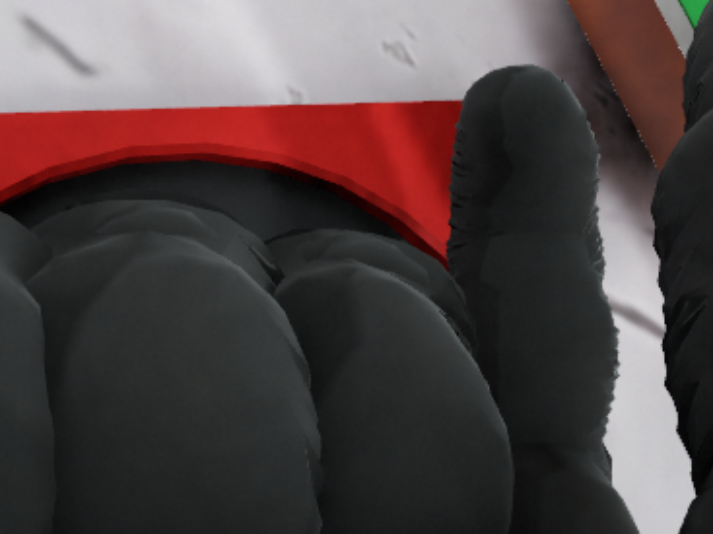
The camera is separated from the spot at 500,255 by 13.0 cm.
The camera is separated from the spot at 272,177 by 15.3 cm.
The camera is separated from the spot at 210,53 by 16.7 cm.
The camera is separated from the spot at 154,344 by 4.8 cm.
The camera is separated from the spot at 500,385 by 12.6 cm.
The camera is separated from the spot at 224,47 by 16.9 cm.
